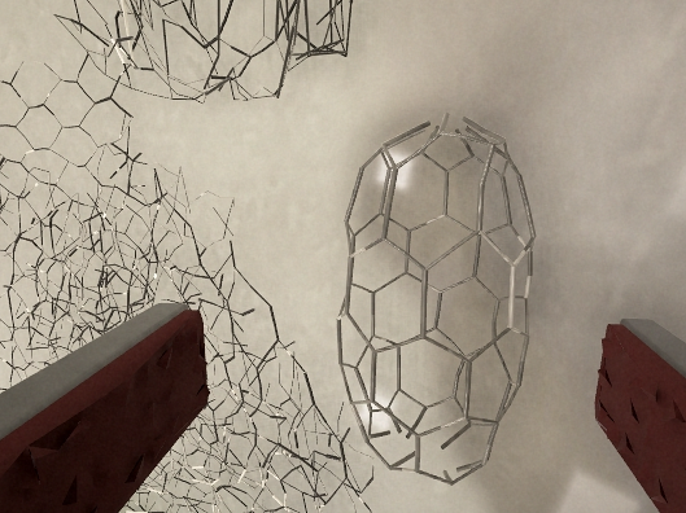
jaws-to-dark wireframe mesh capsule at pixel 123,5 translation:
left by 6.3 cm / up by 6.5 cm / forward by 4.2 cm
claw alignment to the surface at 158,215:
left by 9.0 cm / up by 1.0 cm
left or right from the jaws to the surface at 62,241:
left
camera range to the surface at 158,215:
16.2 cm
